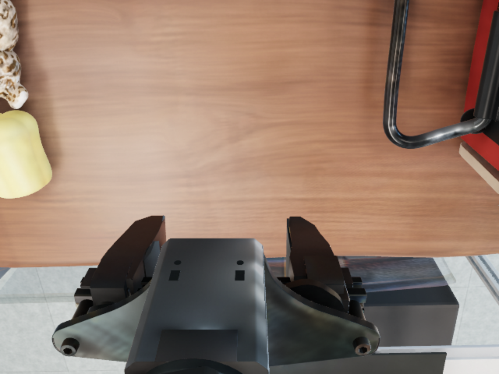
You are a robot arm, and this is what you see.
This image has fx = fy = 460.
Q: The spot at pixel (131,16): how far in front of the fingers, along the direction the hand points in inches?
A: 5.5
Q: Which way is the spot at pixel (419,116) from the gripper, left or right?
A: right
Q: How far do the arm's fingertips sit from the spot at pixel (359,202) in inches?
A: 6.9
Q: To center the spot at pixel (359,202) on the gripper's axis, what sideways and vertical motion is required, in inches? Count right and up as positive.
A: 3.7, -2.3
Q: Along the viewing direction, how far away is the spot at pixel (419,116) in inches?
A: 12.5
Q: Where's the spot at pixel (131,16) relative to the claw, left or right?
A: left
